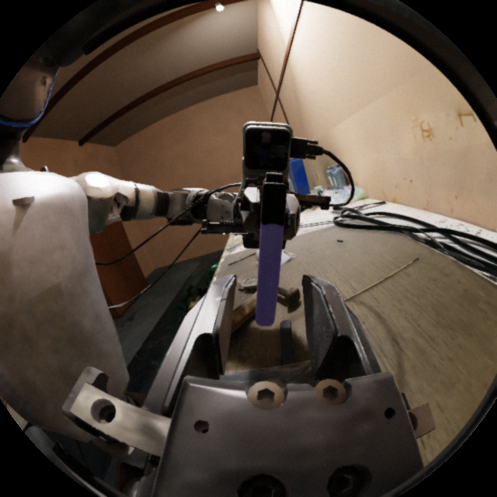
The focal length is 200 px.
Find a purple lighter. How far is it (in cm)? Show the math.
Pixel: (270, 247)
Endpoints: (259, 248), (281, 250)
Apparent size = √((281 − 259)² + (250 − 248)²) = 22 px
Physical size ≈ 1.1 cm
Depth = focal length × physical size / apparent size = 200 × 1.1 / 22 = 10.0 cm
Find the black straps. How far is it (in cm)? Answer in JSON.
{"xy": [408, 230], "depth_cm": 39.3}
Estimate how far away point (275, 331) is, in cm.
26.8
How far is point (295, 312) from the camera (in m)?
0.294
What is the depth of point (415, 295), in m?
0.216
